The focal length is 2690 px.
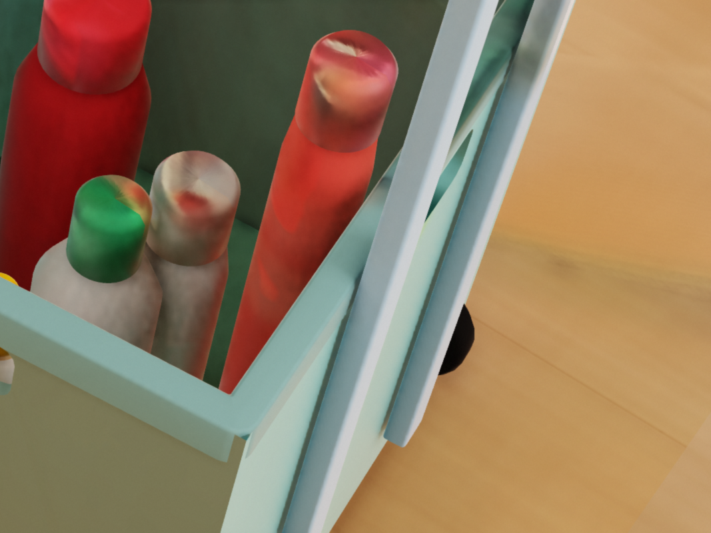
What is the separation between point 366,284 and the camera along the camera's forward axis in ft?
3.712

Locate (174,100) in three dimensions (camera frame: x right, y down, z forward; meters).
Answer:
(-0.104, -0.095, 1.548)

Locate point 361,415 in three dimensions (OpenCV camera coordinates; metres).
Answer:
(0.003, 0.076, 1.371)

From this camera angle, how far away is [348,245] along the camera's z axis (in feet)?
3.757

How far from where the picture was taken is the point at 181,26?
150.2 centimetres

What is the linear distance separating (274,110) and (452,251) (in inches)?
8.17

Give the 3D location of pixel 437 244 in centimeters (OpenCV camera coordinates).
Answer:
(4.0, -1.1, 132.6)

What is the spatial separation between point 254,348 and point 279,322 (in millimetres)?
30

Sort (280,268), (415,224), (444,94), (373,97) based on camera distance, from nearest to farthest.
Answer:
(444,94), (415,224), (373,97), (280,268)

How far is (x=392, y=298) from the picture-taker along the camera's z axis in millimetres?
1148

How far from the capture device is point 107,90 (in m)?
1.334

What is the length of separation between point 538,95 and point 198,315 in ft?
0.726

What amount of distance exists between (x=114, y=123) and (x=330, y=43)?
0.164m

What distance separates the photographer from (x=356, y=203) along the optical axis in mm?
1284

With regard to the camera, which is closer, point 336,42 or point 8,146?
point 336,42

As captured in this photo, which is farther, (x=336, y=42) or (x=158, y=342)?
(x=158, y=342)

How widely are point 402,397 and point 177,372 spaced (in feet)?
1.219

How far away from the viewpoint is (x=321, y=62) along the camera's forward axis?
4.011ft

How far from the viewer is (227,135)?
154.7 cm

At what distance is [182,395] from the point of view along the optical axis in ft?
3.546

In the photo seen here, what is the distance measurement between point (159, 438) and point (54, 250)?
261 mm

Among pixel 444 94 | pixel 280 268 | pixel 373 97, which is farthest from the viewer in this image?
pixel 280 268

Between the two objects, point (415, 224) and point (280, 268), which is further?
point (280, 268)
